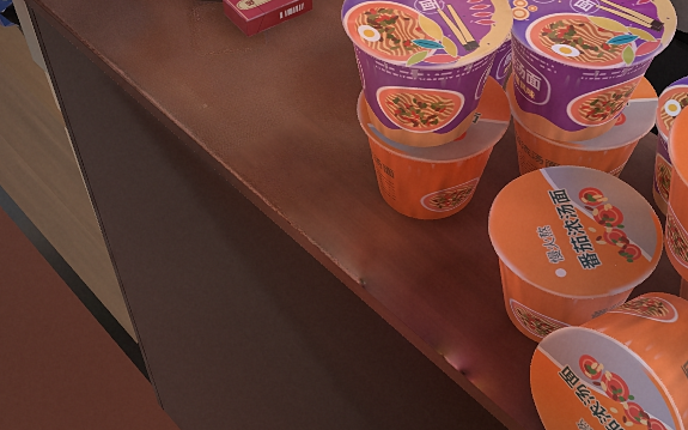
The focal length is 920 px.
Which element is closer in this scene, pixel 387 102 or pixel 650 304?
pixel 650 304

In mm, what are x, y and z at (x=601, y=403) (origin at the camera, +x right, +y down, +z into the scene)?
(181, 133, 641)

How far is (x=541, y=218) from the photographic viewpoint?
0.720m

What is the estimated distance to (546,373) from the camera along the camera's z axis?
2.239ft

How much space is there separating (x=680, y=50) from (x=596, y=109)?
0.353 metres

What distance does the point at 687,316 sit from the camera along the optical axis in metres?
0.656

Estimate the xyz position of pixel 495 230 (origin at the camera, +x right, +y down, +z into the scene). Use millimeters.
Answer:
(119, 12, 713)

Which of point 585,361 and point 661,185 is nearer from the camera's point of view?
point 585,361

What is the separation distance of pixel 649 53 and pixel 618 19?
0.149ft

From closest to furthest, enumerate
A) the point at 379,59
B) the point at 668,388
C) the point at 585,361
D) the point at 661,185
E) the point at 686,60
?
the point at 668,388 < the point at 585,361 < the point at 379,59 < the point at 661,185 < the point at 686,60

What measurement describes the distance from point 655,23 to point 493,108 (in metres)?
0.158

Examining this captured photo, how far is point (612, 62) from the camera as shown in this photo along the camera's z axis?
67.9 cm

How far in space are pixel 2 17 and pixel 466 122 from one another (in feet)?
3.095

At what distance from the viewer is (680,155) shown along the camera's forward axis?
24.10 inches

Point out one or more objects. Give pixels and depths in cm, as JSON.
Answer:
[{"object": "orange noodle cup", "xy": [606, 406], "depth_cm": 63.8}]

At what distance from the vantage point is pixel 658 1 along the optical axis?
72.8 cm

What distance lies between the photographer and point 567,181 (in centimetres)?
74.6

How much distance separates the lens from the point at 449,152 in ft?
2.521
